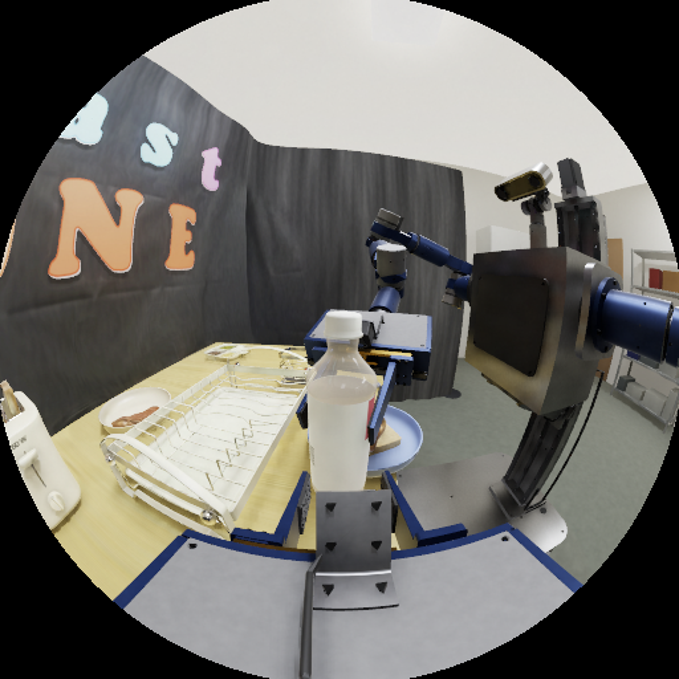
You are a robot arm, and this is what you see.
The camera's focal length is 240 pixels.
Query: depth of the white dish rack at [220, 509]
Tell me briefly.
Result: Around 168 millimetres.
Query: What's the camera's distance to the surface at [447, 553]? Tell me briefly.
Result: Close to 62 millimetres.
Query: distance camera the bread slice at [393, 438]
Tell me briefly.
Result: It's about 403 millimetres away.
